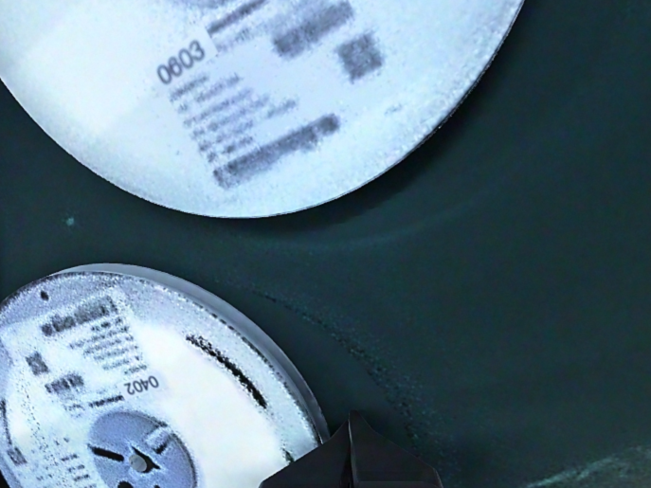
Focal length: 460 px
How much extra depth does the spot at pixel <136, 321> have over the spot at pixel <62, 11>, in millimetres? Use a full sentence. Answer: The depth of the spot at pixel <136, 321> exceeds that of the spot at pixel <62, 11> by 39 millimeters.
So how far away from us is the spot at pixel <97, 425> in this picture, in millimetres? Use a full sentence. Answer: The spot at pixel <97, 425> is at a depth of 208 millimeters.
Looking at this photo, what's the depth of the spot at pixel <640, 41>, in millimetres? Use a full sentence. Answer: The distance between the lens and the spot at pixel <640, 41> is 121 millimeters.
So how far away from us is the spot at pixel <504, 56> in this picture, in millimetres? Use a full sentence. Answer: The camera depth at the spot at pixel <504, 56> is 132 millimeters.
